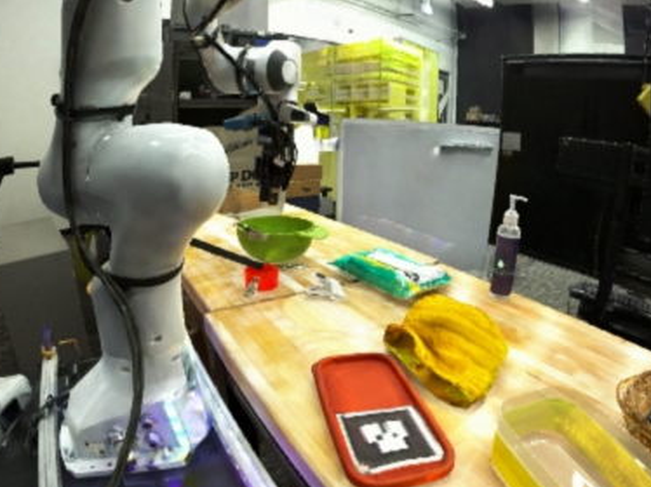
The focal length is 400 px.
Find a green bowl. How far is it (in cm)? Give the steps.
Position in the image: (274, 237)
Opposite edges: (238, 240), (321, 240)
Size in pixels = 321 - 238 = 83 px
True size ≈ 19.1 cm
Distance = focal length · true size / size in pixels = 400 · 19.1 / 83 = 92.0 cm
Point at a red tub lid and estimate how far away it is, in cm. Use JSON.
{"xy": [411, 442], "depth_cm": 39.2}
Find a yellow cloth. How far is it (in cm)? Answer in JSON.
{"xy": [442, 341], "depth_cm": 53.6}
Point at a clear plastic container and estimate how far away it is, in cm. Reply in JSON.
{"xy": [578, 482], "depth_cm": 31.4}
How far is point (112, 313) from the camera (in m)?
0.38
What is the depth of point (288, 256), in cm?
90.5
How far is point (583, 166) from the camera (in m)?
1.29
